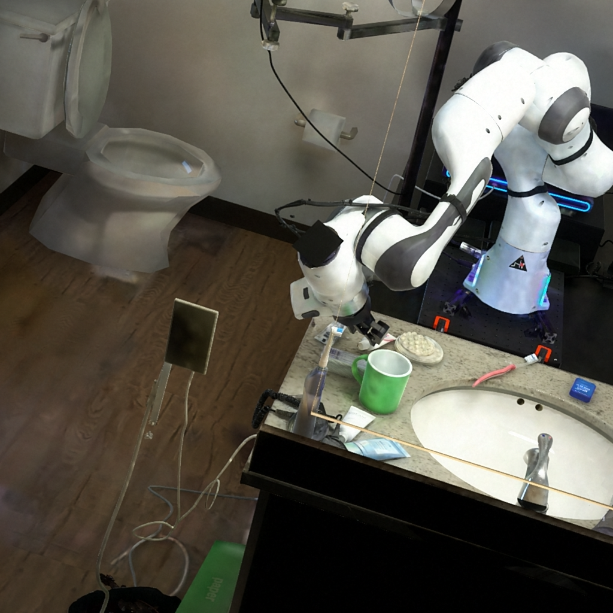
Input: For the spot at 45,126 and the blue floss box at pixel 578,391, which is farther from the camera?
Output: the spot at 45,126
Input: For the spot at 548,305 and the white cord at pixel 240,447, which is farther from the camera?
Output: the spot at 548,305
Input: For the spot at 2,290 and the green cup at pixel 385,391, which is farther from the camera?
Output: the spot at 2,290
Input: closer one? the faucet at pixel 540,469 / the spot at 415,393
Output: the faucet at pixel 540,469
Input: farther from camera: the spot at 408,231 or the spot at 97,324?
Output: the spot at 97,324
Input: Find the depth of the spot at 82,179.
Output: 360 cm
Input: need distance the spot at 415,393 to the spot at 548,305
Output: 53 cm
